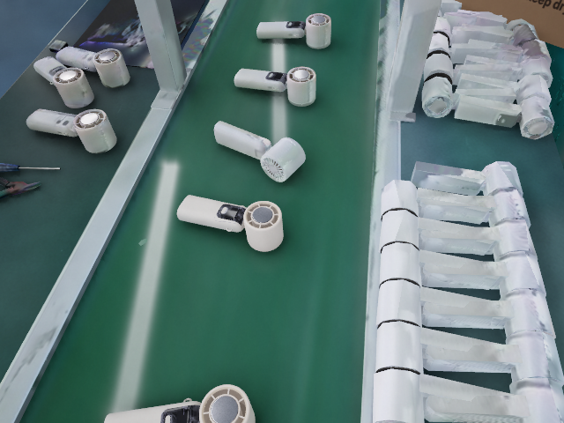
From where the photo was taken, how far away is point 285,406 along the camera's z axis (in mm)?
529

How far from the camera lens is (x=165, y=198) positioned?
0.732 metres

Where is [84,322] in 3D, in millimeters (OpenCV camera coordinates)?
(-264, 148, 603)

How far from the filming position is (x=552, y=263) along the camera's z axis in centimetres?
63.4

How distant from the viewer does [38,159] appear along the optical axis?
30.66 inches

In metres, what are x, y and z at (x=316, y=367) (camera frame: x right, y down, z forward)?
(0.044, 0.196, 0.556)

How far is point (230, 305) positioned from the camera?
2.007 feet

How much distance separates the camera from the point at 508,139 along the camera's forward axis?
793 millimetres

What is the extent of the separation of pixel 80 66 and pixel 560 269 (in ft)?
3.056

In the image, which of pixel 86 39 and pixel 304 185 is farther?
pixel 86 39

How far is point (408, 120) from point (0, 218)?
0.705 metres

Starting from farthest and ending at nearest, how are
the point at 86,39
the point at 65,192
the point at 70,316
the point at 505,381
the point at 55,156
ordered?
the point at 86,39
the point at 55,156
the point at 65,192
the point at 70,316
the point at 505,381

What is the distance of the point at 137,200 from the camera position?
73.1 centimetres

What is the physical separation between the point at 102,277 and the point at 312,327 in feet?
1.010

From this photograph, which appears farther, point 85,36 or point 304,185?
point 85,36

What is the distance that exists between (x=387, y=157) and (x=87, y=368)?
1.824ft

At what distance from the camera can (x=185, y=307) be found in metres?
0.612

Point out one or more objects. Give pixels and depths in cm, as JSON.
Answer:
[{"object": "cream handheld fan", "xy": [226, 216], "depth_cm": 65.7}, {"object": "pliers", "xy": [10, 186], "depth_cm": 73.2}]
